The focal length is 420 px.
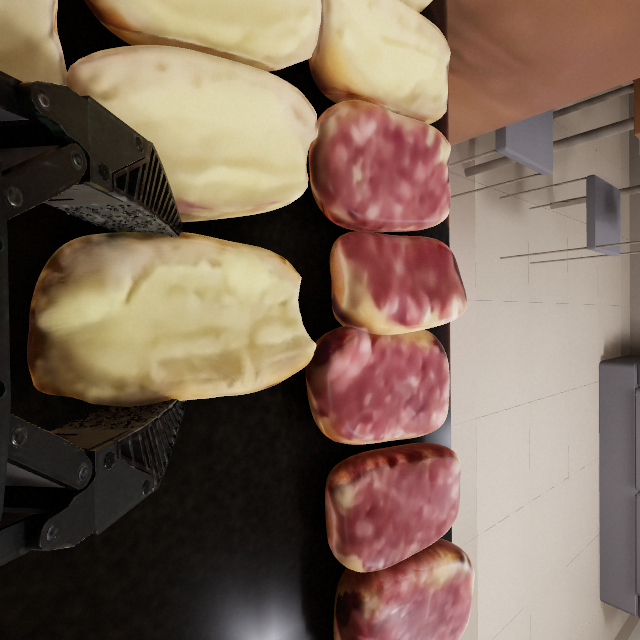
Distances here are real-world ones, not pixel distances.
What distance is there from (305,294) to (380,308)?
0.160ft

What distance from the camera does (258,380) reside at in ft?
0.633

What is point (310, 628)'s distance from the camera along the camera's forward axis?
10.51 inches

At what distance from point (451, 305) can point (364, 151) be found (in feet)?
0.390

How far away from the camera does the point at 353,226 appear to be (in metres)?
0.266

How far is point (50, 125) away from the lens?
0.344 ft

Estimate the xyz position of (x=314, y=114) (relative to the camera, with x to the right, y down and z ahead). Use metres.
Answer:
(-0.003, -0.113, 0.232)

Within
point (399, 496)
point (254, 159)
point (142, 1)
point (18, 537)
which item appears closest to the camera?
point (18, 537)

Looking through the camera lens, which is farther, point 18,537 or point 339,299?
point 339,299

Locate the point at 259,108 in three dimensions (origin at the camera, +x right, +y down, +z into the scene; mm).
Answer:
(-30, -104, 207)

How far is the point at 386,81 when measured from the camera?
27.0cm

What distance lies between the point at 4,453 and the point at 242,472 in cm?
17.6

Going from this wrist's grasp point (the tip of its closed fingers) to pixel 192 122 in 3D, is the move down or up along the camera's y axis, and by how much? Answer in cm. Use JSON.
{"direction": "up", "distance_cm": 8.6}

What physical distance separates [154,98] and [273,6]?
0.281 ft

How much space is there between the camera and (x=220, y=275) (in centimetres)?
18.9

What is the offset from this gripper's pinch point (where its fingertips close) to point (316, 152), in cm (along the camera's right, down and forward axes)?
(6.5, -9.6, 4.2)

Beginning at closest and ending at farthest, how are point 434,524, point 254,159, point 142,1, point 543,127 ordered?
point 142,1 < point 254,159 < point 434,524 < point 543,127

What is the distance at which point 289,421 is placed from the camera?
257 mm

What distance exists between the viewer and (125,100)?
16.7 cm

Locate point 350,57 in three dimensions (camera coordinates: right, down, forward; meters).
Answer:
(0.018, -0.156, 0.250)

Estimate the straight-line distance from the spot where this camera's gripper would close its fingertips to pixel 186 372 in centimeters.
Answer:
3.9

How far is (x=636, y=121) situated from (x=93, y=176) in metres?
2.036

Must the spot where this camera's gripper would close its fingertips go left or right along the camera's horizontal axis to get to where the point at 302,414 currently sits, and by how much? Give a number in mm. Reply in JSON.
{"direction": "right", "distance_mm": 56}

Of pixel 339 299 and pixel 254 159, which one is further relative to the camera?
pixel 339 299

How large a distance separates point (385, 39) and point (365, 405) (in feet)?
0.754

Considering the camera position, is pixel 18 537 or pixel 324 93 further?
pixel 324 93

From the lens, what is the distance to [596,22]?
55.9 centimetres
